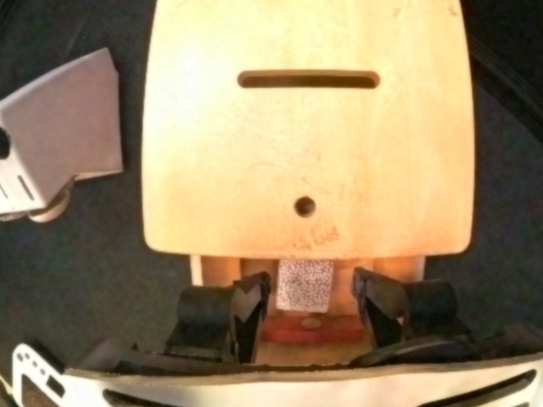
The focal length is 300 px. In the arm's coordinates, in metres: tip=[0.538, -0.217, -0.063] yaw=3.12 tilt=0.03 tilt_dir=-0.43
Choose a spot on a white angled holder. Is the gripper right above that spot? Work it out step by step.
White angled holder: at (84, 102)
Going straight down, the gripper lands at: (309, 263)
Gap right in the picture ≈ -0.163 m
Gap up in the picture ≈ 0.115 m
Picture right, in the arm's axes = (cos(yaw), sin(yaw)) = (cos(3.12), sin(3.12)) = (-1.000, 0.022)
Picture up, in the arm's axes = (-sin(yaw), cos(yaw)) = (-0.022, -1.000)
Move = gap right * picture right + gap up * picture up = -0.163 * (-1.000, 0.022) + 0.115 * (-0.022, -1.000) = (0.160, -0.119) m
Target = tip + move = (0.538, -0.217) + (0.160, -0.119) = (0.698, -0.336) m
Length of the move = sqrt(0.160^2 + (-0.119)^2) = 0.199 m
Lined up (within 0.02 m)? 0.199 >= 0.02, so no
